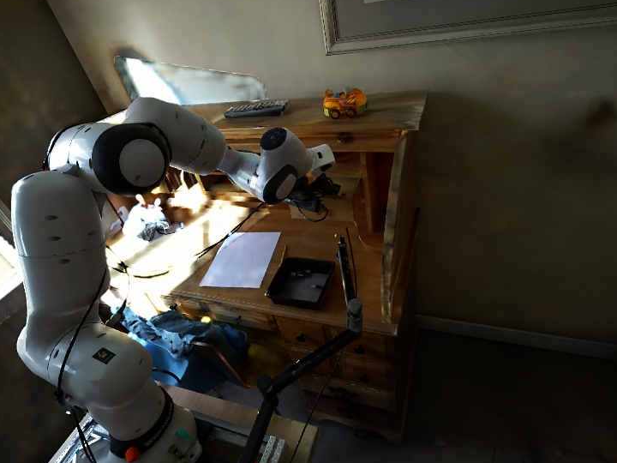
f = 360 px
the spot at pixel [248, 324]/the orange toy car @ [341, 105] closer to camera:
the orange toy car @ [341, 105]
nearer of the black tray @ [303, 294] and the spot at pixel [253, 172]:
the spot at pixel [253, 172]
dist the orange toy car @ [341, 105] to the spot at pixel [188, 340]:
77 centimetres
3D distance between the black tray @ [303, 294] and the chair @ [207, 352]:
32 centimetres
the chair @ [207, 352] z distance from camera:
101 centimetres
